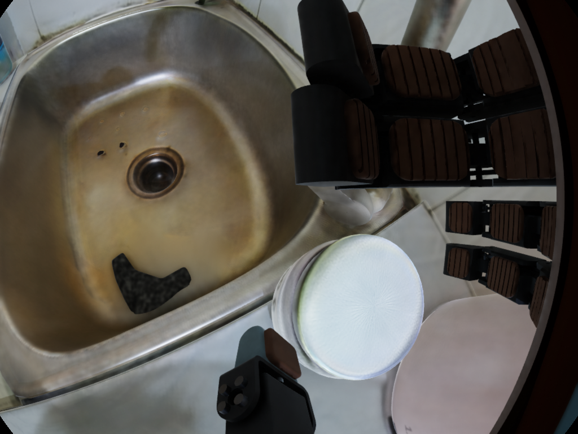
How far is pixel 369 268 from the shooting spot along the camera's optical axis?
0.109 metres

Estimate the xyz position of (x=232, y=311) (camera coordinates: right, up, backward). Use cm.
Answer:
(-3.7, -6.3, -15.0)

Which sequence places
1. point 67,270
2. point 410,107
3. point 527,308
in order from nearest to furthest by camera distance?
point 410,107, point 527,308, point 67,270

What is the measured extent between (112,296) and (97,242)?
9.5cm

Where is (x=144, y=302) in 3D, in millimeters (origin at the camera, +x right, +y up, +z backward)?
(-206, -121, -288)

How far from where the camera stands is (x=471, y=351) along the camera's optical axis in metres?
0.102

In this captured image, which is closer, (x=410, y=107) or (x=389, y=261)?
(x=410, y=107)

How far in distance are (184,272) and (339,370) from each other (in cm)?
29.6

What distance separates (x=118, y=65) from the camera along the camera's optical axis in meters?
0.360

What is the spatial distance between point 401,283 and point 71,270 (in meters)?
0.406

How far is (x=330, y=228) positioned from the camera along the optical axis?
0.201 metres

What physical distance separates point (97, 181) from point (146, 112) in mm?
187

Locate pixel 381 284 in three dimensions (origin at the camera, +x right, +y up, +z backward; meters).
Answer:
(0.045, -0.033, -0.108)

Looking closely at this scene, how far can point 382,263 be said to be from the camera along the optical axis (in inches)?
4.44

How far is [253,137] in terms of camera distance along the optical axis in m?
0.411

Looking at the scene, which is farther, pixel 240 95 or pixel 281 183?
pixel 240 95

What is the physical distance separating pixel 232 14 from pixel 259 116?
213 millimetres

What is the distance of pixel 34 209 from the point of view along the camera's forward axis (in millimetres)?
199

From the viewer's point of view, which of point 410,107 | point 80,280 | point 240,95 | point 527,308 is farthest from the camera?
point 240,95

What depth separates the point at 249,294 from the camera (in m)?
0.158

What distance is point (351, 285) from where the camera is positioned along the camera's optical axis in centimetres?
10.3

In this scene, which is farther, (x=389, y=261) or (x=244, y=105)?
(x=244, y=105)

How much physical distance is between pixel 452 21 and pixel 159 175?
507 mm
